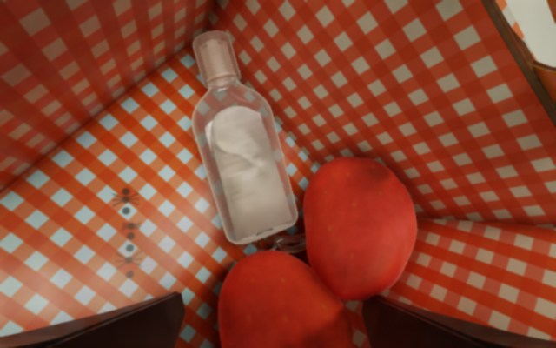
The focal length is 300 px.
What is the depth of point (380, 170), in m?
0.126
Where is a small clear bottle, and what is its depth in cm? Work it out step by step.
Pixel: (239, 130)
Endpoints: (220, 78), (264, 237)
Size in pixels = sqrt((264 - 220)^2 + (237 - 78)^2) = 165 px
Real size: about 6.9 cm
Distance = focal length * real size / size in pixels = 300 * 6.9 / 165 = 12.5 cm
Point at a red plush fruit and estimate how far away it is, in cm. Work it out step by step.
Pixel: (347, 205)
Endpoints: (355, 157), (366, 300)
Size in pixels = sqrt((366 - 355)^2 + (300 - 157)^2) = 143 px
Real size: about 5.7 cm
Distance = focal length * real size / size in pixels = 300 * 5.7 / 143 = 12.0 cm
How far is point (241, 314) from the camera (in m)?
0.102
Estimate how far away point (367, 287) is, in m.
0.104
